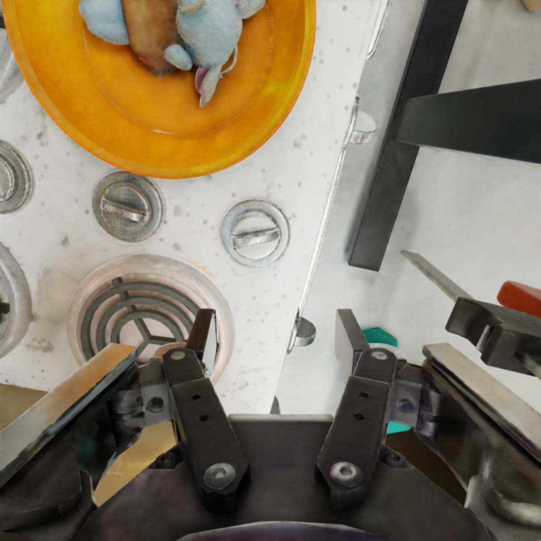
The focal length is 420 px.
Test item: indicate whether the point at [510, 343] is located left or right of the gripper.
Answer:
right
Which ways, and how much each, should the gripper shift so its fingertips land on the hob knob at [118, 205], in cm?
Answer:
left 10.8, up 2.8 and forward 12.0
Is the separation between the stove knob at [250, 238] and the tool tip below 30 cm?
Answer:
yes
Report the horizontal and vertical correction that brings the gripper in line with the point at [535, 346]. In cm, please.
Answer:
right 13.0 and down 2.2
Forward gap along the tool axis between gripper tips and the oven knob at [304, 334], in cm? Leave out the unit.
Answer:
17.3
Is the point at [230, 232] positioned less than 23 cm from the arm's fingertips?
Answer:
yes
